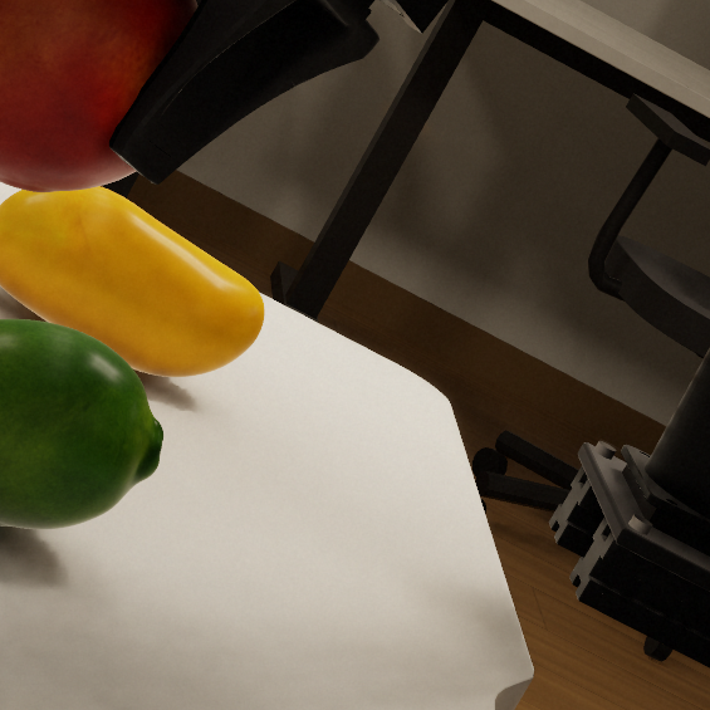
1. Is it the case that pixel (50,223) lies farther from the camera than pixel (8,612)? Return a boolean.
True
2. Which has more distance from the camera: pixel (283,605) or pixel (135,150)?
Pixel (283,605)
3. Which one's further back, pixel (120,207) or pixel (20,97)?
Pixel (120,207)
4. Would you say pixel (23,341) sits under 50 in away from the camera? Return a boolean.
True
